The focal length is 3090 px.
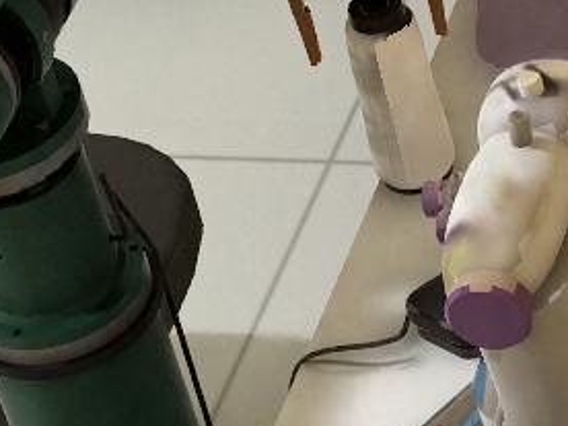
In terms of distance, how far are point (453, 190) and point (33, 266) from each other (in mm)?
477

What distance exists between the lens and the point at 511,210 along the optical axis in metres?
1.631

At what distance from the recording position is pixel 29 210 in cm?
206.8

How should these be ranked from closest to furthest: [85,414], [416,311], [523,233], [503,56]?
[523,233], [416,311], [503,56], [85,414]

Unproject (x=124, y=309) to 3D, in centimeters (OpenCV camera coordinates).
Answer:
(-11.0, 6.7, 213.3)

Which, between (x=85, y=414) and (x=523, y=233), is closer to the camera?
(x=523, y=233)

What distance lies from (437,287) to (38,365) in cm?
37.8

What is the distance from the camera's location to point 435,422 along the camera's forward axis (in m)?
1.802

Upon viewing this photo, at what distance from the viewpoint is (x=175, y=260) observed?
2.610m

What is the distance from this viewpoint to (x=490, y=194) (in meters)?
1.643

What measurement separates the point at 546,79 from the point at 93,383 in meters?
0.562

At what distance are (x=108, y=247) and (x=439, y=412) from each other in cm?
40.1

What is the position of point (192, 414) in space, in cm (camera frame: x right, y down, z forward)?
(-6.7, 14.7, 225.2)

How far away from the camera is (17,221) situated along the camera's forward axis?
2.071 metres

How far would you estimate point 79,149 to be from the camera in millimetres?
2095

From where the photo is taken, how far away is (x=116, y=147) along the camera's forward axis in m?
2.727

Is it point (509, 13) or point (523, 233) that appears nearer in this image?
point (523, 233)
